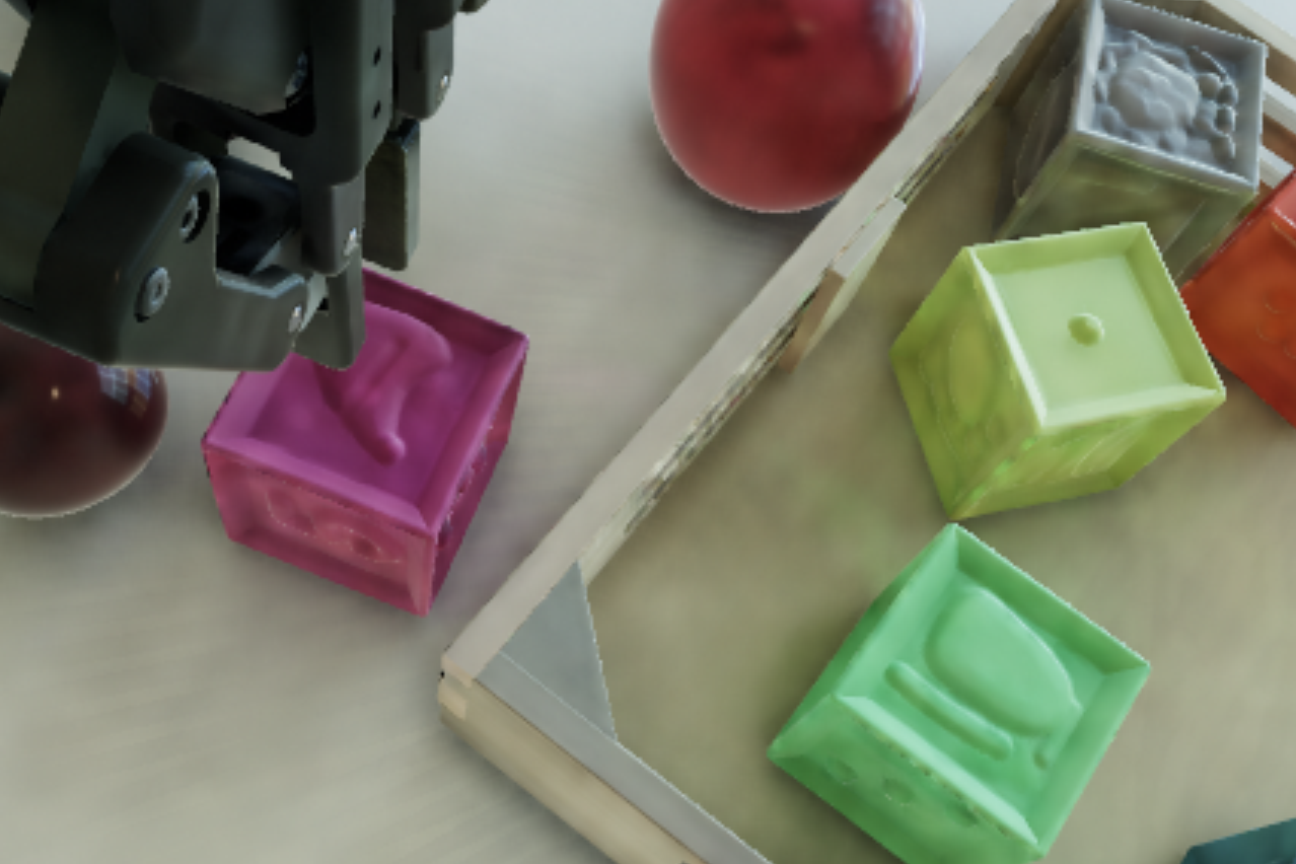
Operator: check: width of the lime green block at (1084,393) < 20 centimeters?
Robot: yes
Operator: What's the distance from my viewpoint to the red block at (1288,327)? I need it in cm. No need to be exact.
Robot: 37
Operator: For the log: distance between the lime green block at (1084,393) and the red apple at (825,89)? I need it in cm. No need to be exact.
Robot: 10
